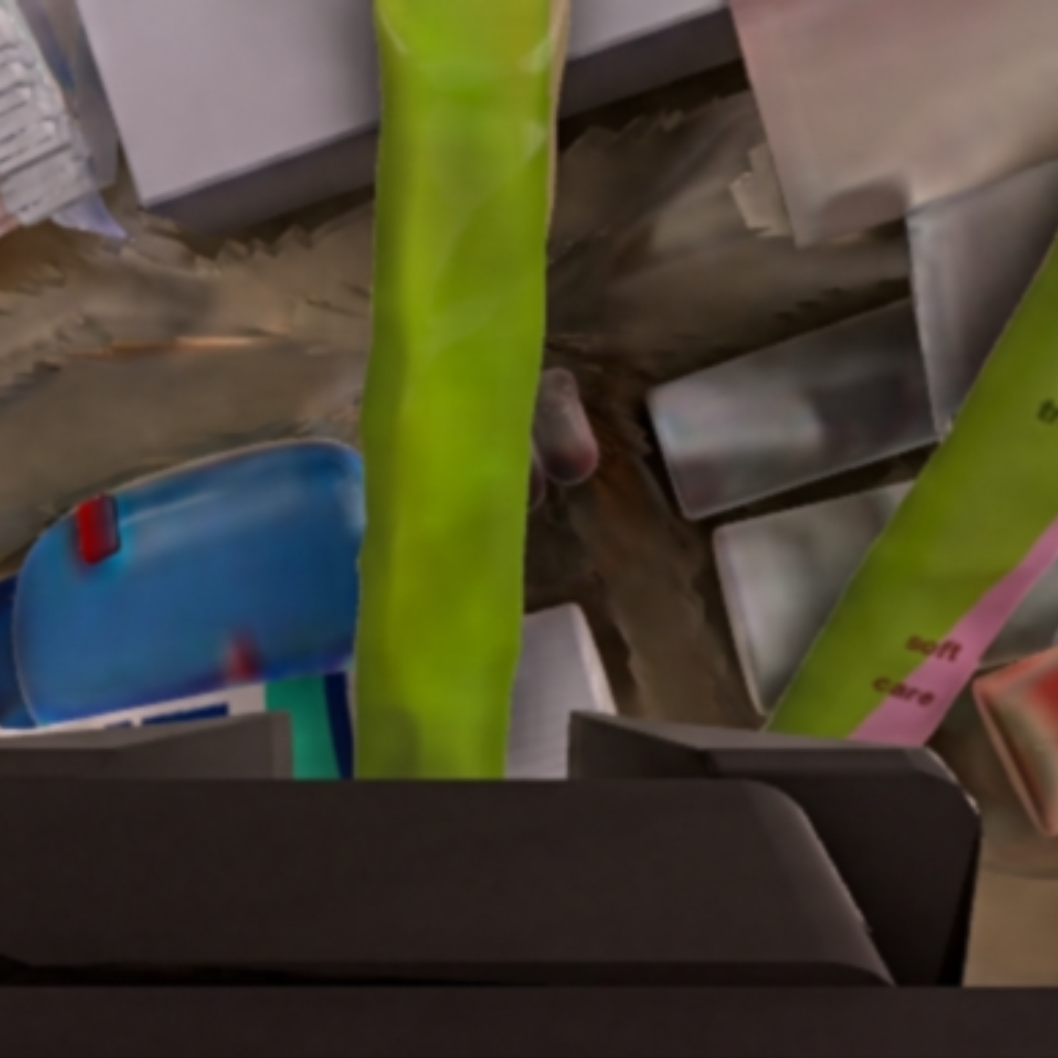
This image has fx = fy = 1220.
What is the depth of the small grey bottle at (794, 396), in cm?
20.3
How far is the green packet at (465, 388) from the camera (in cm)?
17.0
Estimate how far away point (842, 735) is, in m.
0.191
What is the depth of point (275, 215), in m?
0.202
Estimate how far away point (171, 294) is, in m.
0.201
